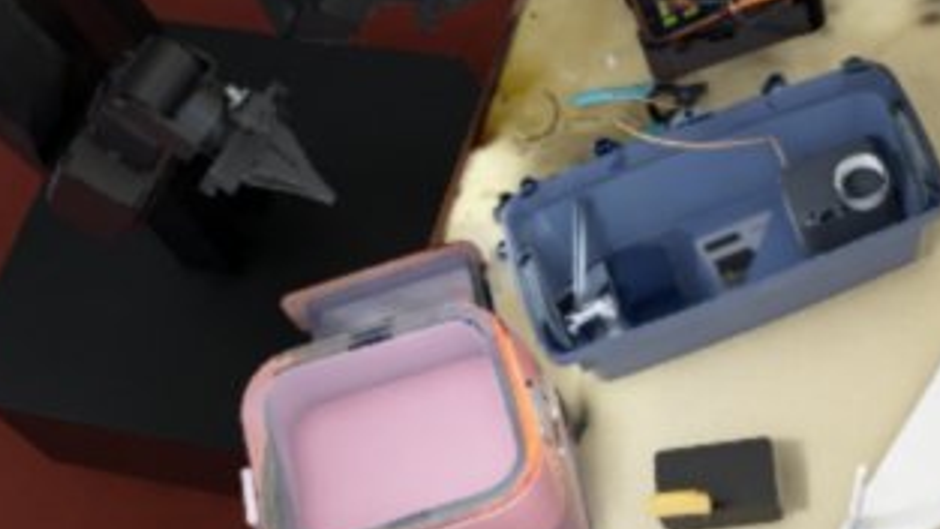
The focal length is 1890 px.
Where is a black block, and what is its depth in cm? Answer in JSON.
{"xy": [689, 497], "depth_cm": 159.2}
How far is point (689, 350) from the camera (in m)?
1.764
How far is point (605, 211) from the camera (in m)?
1.800
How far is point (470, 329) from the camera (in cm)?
162.4
